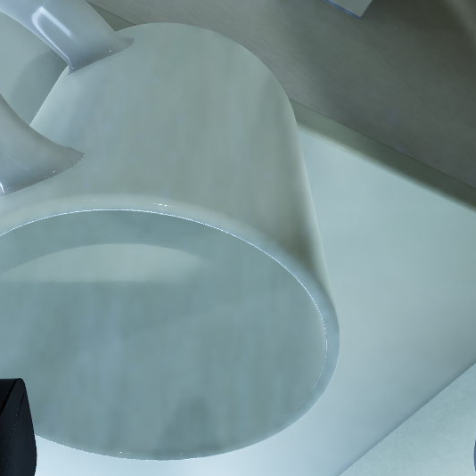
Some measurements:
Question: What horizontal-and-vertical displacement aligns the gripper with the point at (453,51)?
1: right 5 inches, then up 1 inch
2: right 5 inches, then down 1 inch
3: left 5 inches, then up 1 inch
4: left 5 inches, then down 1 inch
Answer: 1

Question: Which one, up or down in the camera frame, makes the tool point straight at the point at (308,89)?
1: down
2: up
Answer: 2

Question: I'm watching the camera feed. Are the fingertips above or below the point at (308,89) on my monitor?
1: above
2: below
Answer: 2

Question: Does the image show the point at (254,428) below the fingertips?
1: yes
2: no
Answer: 1

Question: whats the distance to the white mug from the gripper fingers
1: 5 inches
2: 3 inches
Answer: 1

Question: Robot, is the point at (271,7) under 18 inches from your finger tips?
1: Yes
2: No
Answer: 1

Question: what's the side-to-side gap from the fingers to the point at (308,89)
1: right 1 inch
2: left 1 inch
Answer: 1

